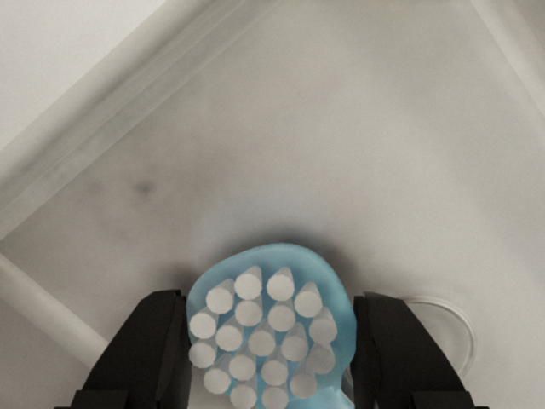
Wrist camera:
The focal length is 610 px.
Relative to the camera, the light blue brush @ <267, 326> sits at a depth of 132 mm.
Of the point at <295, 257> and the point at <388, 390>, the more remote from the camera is the point at <295, 257>.
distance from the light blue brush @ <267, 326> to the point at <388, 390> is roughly 30 mm
